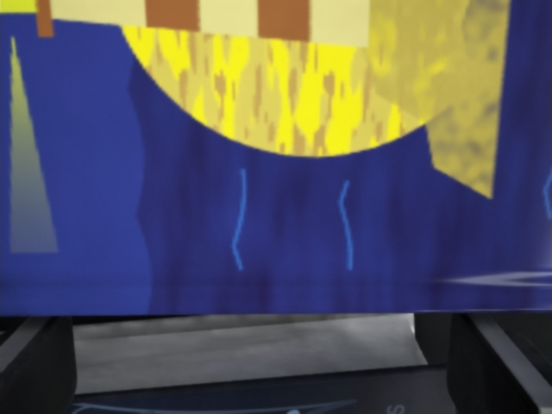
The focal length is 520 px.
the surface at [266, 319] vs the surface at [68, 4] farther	surface at [266, 319]
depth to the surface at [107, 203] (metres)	0.097
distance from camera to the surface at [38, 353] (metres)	0.101
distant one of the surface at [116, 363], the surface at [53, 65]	surface at [116, 363]
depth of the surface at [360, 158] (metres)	0.096
